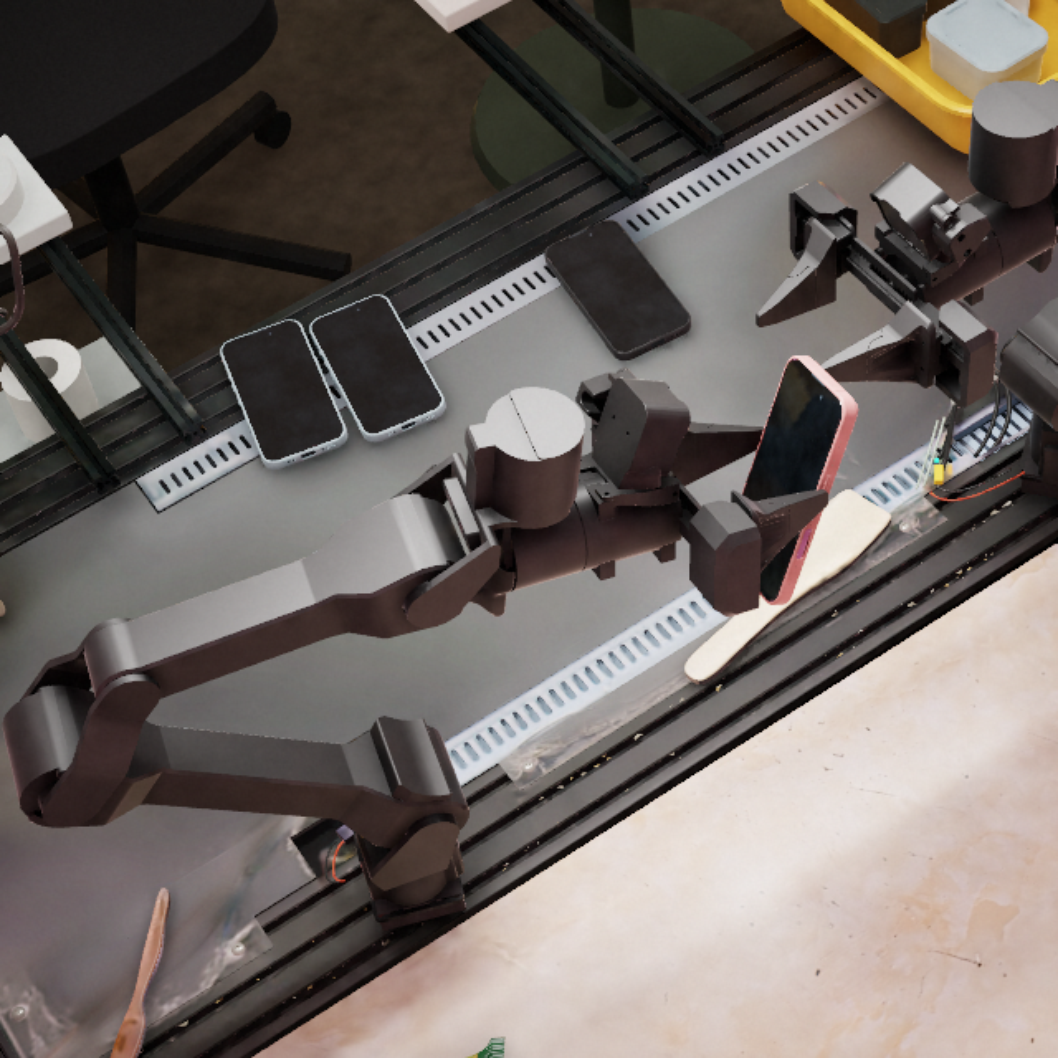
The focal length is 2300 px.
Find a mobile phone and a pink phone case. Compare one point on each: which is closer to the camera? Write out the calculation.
Mobile phone: pixel (364, 359), depth ≈ 195.6 cm
Pink phone case: pixel (848, 414), depth ≈ 139.1 cm
Comparison: 139.1 < 195.6
Closer: pink phone case
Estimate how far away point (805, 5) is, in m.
2.110
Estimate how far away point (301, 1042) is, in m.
1.586
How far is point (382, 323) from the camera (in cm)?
197.9
